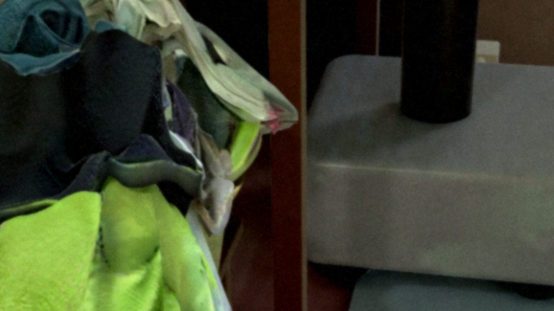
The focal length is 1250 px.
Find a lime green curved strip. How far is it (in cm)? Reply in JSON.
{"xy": [247, 150], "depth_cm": 149.0}
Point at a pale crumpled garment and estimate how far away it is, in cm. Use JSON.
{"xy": [219, 66], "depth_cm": 160.4}
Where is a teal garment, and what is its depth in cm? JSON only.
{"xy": [24, 19], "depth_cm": 143.4}
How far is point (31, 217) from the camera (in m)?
1.15
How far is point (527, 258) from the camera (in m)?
2.09
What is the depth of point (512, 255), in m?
2.09
